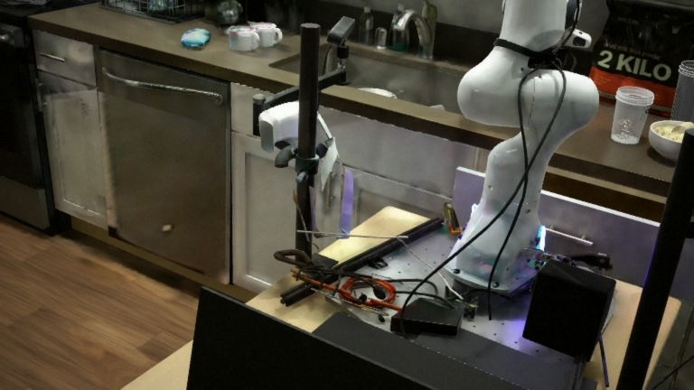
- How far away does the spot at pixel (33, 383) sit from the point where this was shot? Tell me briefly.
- Roughly 2.39 m from the viewpoint.
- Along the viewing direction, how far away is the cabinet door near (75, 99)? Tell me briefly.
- Maybe 2.84 m.
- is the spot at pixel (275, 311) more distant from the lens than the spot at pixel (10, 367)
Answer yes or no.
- no
